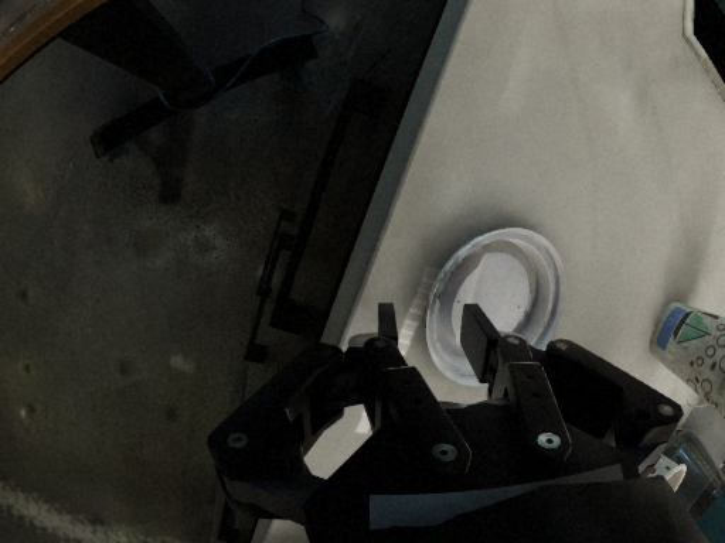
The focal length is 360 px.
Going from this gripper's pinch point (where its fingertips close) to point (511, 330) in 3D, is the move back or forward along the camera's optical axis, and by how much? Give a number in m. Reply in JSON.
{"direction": "forward", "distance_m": 0.039}

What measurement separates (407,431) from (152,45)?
0.542 meters

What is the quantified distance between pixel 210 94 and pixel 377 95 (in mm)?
667

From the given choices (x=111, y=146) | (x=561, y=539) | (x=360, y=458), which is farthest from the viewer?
(x=111, y=146)

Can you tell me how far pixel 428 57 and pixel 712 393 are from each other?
0.335 m

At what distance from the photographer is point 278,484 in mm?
72

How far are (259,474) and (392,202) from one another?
13.5 cm

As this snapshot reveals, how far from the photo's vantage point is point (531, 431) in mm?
71

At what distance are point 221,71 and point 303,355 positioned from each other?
0.851 metres

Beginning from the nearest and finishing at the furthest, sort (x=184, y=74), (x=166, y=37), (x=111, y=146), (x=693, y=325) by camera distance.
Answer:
(x=693, y=325) < (x=166, y=37) < (x=184, y=74) < (x=111, y=146)

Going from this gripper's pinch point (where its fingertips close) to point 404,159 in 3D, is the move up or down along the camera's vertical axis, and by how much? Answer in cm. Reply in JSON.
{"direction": "up", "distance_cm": 8.1}

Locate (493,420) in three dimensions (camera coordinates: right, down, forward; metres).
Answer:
(0.035, 0.040, 0.086)

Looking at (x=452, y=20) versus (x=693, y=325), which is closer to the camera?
(x=452, y=20)

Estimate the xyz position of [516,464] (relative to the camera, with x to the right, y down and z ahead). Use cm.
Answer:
(3.6, 4.5, 6.9)

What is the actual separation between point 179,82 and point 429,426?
0.742 metres

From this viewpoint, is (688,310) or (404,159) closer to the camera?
(404,159)

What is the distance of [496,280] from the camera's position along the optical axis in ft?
0.636

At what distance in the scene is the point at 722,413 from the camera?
169 mm

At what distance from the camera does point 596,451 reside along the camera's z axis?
69 millimetres

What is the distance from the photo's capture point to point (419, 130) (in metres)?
0.164

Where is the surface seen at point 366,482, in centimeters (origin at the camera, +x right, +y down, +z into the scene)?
(0.1, 4.5, 6.8)

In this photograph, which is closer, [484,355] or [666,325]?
[484,355]

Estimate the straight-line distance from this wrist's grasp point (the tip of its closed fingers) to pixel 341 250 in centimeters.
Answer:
9.2

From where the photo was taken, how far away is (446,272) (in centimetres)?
17.5

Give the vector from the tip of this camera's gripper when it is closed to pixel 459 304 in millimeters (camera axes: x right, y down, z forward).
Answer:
(20, -7, 16)

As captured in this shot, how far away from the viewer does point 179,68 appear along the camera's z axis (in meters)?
0.500

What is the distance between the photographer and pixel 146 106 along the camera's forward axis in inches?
27.60
